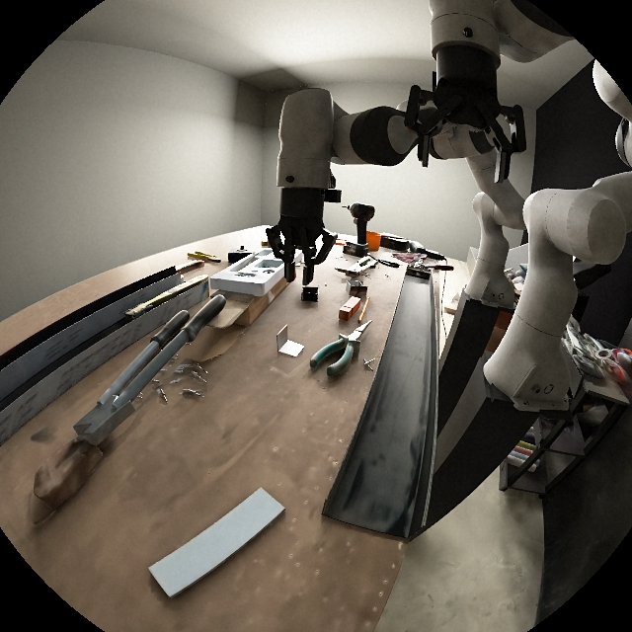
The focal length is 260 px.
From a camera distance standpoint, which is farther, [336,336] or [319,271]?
[319,271]

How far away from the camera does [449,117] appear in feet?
0.687

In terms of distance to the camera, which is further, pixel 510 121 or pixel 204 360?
pixel 204 360

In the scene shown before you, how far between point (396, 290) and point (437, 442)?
0.491 m

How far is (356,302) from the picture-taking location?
657 mm

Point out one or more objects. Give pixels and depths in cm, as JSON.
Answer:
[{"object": "pale grey strip", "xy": [211, 541], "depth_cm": 17.9}, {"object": "white tray", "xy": [260, 289], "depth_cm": 56.4}, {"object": "metal angle bracket", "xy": [288, 350], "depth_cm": 49.7}]

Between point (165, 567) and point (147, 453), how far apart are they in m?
0.157

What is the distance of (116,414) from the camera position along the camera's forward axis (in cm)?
26.1

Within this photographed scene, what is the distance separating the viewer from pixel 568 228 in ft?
0.770

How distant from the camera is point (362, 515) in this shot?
0.224 metres

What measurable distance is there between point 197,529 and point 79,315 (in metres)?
0.475

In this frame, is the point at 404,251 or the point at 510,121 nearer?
the point at 510,121

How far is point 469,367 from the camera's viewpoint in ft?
2.993

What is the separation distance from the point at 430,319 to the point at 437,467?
38.8 centimetres

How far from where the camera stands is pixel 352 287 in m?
0.750

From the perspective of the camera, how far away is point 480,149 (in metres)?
0.471

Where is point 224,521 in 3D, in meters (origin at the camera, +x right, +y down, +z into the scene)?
(-0.095, 0.215, 0.203)

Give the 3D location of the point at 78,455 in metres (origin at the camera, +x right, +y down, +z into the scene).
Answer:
(-0.300, 0.176, 0.199)
